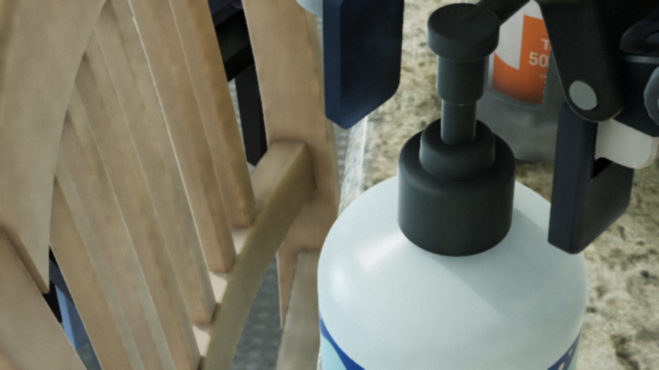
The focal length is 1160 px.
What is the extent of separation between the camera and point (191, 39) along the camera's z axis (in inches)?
27.88

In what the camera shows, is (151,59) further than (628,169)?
Yes

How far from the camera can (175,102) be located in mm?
684

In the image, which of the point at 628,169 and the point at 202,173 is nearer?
the point at 628,169

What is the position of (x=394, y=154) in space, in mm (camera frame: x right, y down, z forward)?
(27, -13, 491)

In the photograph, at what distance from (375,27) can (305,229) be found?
0.683 meters

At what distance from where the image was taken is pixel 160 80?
2.216 feet

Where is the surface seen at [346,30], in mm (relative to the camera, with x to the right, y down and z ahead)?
(4, -34, 257)

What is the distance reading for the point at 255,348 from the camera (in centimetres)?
168.8

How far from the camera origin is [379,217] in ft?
0.931

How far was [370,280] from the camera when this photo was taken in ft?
0.895

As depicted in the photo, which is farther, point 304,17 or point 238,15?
point 238,15

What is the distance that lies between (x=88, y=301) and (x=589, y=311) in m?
0.234

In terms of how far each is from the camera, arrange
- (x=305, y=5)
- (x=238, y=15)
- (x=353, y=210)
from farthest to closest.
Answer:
(x=238, y=15) > (x=353, y=210) > (x=305, y=5)

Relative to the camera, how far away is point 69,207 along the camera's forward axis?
499 millimetres

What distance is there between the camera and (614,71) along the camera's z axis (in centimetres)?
20.4

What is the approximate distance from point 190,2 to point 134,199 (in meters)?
0.140

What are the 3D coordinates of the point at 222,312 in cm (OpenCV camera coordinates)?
(-7.0, 8.3, 76.1)

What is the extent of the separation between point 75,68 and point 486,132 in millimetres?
303

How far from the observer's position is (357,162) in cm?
49.2

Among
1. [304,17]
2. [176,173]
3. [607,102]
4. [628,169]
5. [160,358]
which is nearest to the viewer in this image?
[607,102]

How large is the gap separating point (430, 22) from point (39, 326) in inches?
8.79

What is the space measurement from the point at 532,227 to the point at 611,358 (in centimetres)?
14.3
